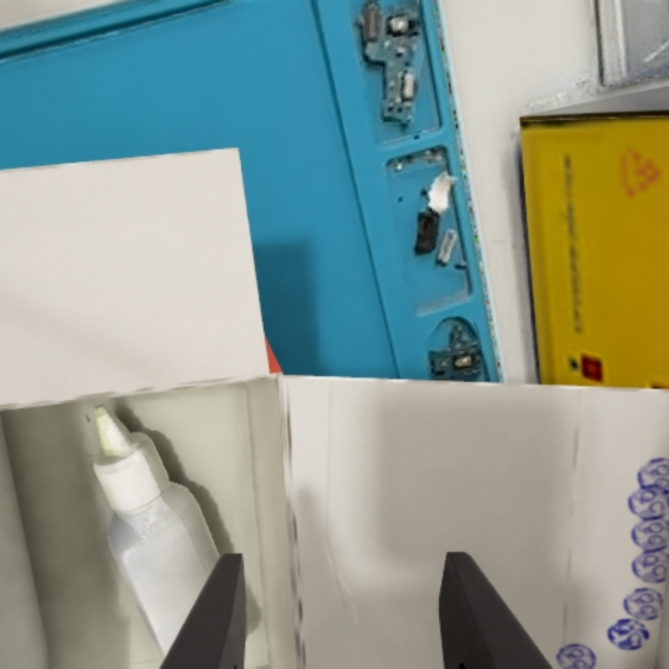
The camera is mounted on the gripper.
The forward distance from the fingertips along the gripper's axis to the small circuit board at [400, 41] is 7.4 in.
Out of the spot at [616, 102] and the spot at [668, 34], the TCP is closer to the spot at [616, 102].
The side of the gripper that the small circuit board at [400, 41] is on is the right.
